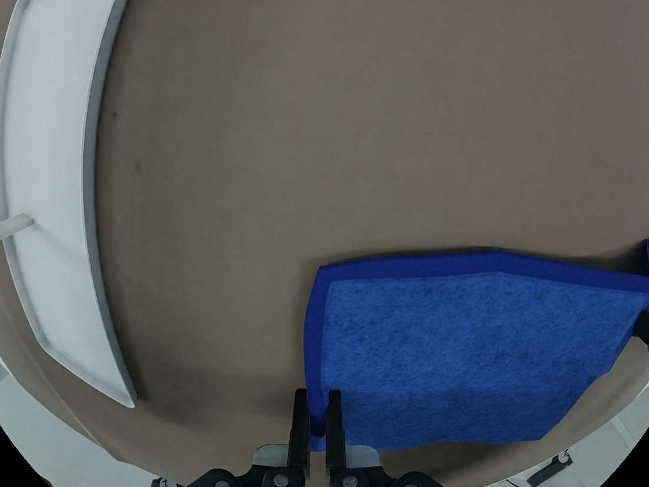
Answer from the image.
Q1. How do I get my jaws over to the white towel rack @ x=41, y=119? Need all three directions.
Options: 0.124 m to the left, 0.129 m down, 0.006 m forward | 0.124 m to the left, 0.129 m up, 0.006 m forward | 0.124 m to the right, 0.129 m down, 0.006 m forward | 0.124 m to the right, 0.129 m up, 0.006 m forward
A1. 0.124 m to the left, 0.129 m up, 0.006 m forward

